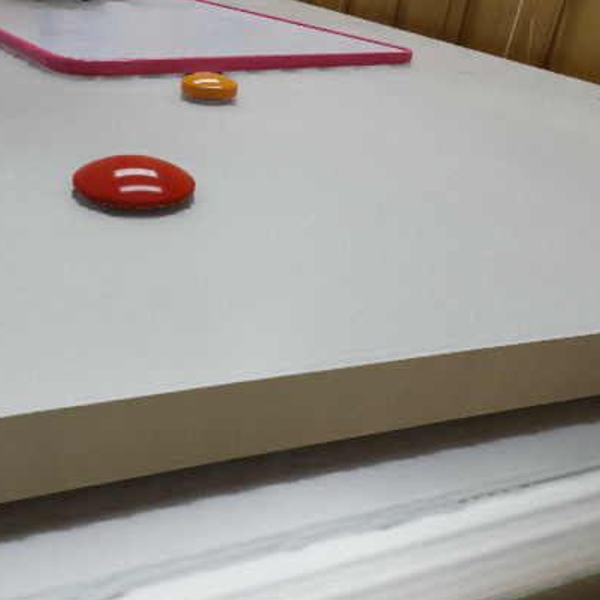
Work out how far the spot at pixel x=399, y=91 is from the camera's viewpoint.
0.401 m
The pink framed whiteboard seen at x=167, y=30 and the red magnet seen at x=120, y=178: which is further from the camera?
The pink framed whiteboard
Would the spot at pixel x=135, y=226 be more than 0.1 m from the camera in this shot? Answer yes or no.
Yes
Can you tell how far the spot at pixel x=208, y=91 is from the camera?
0.310 m
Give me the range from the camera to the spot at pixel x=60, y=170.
0.204 m
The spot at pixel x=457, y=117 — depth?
0.355 m
